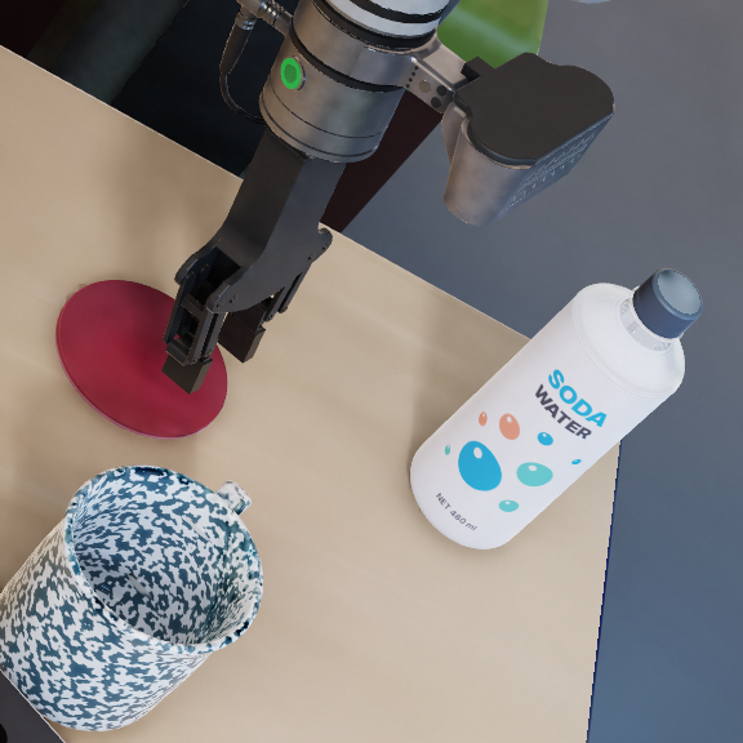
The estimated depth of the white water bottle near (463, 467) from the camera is 1190 mm.
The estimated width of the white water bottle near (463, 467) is 66 mm.
